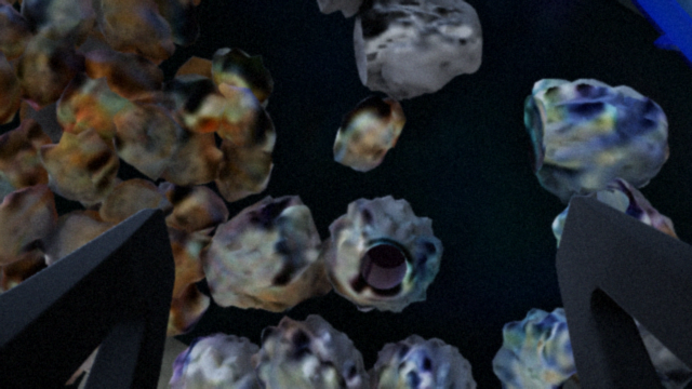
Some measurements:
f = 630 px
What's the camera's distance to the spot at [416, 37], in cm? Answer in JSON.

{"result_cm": 19.8}

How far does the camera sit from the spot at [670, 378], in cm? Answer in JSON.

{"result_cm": 20.3}

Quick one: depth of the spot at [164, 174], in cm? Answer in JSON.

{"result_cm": 21.2}

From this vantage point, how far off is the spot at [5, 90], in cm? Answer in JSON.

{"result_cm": 18.7}

